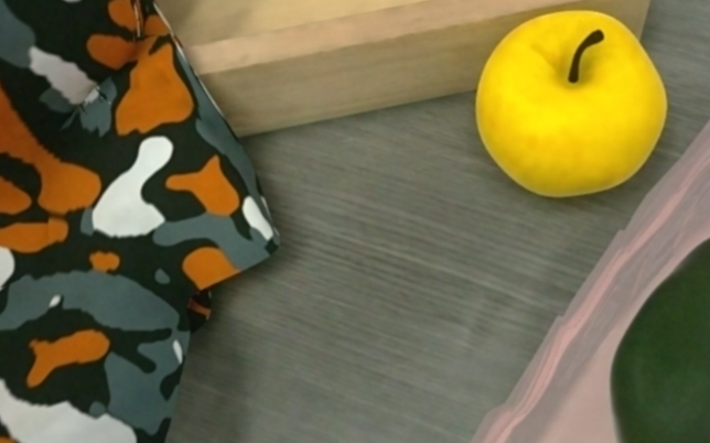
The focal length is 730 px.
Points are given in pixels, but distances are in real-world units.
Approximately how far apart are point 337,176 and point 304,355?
0.086m

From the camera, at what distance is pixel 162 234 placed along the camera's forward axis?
317mm

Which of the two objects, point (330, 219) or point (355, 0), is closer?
point (330, 219)

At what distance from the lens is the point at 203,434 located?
0.318 m

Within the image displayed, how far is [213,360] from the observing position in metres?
0.330

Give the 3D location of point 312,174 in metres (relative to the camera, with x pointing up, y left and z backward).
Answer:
(0.022, 0.019, -0.357)

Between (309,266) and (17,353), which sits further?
(309,266)

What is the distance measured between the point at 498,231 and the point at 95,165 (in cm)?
17.4

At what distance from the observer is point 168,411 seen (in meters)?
0.271

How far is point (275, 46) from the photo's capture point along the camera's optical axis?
0.321 meters

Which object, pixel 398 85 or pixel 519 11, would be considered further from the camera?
pixel 398 85

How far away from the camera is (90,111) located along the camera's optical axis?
327mm

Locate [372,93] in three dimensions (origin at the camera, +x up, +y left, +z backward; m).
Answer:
(0.061, -0.009, -0.349)

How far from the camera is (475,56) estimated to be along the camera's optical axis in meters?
0.332

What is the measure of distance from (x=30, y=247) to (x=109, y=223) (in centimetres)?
2.9

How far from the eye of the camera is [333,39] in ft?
1.042

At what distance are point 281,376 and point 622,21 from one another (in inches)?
8.66

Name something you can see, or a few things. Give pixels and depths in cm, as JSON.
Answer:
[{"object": "yellow fruit", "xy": [558, 101], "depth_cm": 26.7}]
